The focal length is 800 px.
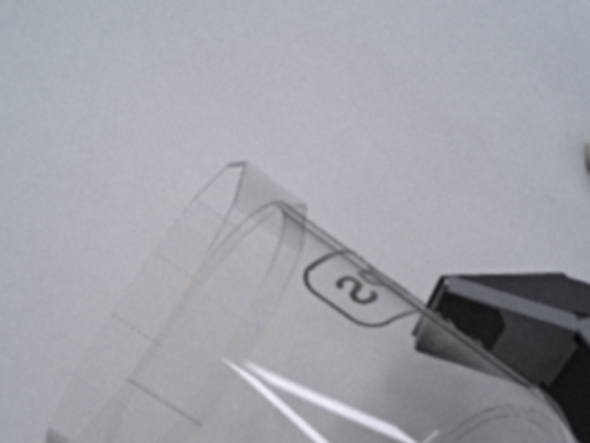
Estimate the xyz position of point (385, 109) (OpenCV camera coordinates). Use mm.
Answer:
(41, -52, 372)

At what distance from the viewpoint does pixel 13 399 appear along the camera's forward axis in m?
0.187

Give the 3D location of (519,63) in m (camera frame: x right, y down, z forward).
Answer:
(0.139, -0.099, 0.504)

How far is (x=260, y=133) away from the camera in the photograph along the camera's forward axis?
0.305 metres

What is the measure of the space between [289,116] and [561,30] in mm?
348

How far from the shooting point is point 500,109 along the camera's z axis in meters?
0.446

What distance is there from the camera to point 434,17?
47.1cm

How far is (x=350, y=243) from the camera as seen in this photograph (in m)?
0.297

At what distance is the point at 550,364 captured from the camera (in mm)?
229

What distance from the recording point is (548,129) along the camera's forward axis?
1.535 ft

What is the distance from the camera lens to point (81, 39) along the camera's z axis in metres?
0.278
